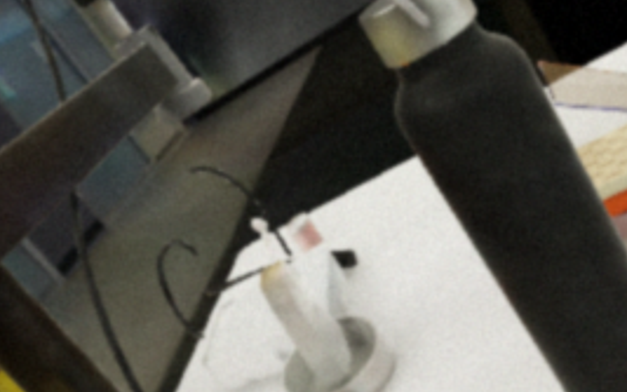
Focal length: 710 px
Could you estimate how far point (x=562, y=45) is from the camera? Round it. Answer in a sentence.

Point (x=562, y=45) has a depth from the camera of 1.92 m.

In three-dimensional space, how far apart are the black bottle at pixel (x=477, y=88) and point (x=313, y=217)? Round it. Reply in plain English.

Straight-line distance, the black bottle at pixel (x=477, y=88) to point (x=313, y=217): 0.70 m.

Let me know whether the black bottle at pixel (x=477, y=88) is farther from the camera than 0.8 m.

No.

